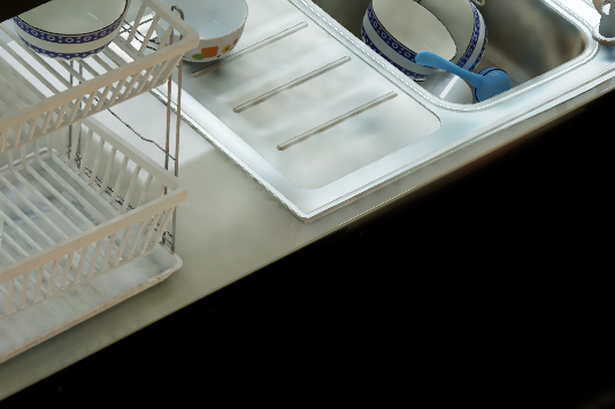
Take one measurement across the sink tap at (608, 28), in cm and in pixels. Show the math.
Real size ≈ 6.3 cm
Edges: (608, 4), (608, 47)
Apparent size = 47 − 4 = 43 px
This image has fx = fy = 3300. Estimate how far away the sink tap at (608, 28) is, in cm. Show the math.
Distance from the camera = focal length × real size ÷ apparent size = 3300 × 6.3 ÷ 43 = 483.5 cm
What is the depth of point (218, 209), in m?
4.581
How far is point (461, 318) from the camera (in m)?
4.960
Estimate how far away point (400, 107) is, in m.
4.767
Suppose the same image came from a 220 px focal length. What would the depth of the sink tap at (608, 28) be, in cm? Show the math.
Distance from the camera = focal length × real size ÷ apparent size = 220 × 6.3 ÷ 43 = 32.2 cm
